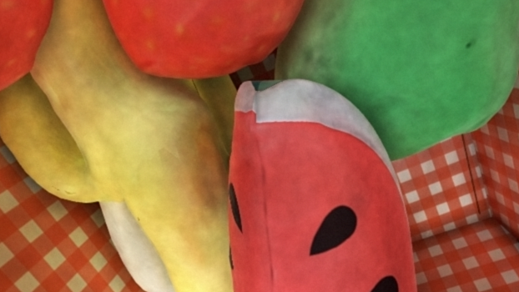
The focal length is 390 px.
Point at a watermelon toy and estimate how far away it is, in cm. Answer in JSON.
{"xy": [334, 250], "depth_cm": 8.1}
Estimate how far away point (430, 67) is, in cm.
8.2
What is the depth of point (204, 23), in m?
0.080
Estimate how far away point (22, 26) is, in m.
0.083
